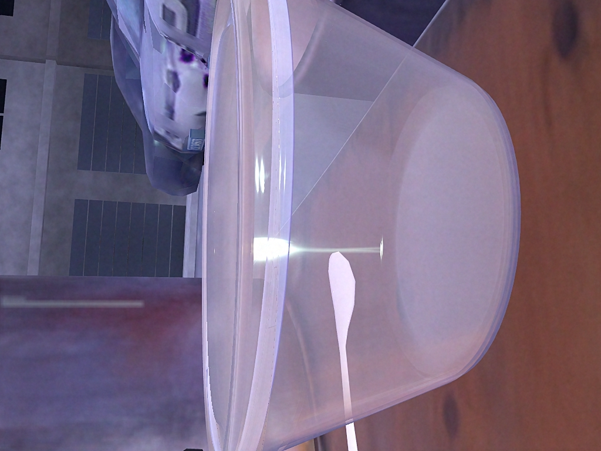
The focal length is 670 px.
Input: distance from camera to the clear plastic lid at <251, 270>? Use a full sentence.
Output: In this image, the depth of the clear plastic lid at <251, 270> is roughly 12.2 centimeters.
Input: Estimate how far from the lens the clear plastic bowl at <364, 245> is. Use a full sentence.
Output: Looking through the camera, the clear plastic bowl at <364, 245> is about 13.6 centimeters away.
Input: what is distance of the spot at <23, 328> to the camera
Use a full sentence.
Output: In camera coordinates, the spot at <23, 328> has a depth of 34.5 centimeters.
Input: Where along the depth axis is the spot at <4, 298>, counting from the camera? Use a full sentence.
Output: The spot at <4, 298> is at a depth of 36.9 centimeters.
Input: Could you check which is nearer to the camera, the spot at <53, 303> or the spot at <73, 446>? Use a full sentence.
Output: Weighing the spot at <53, 303> against the spot at <73, 446> for camera distance, the nearer is the spot at <73, 446>.
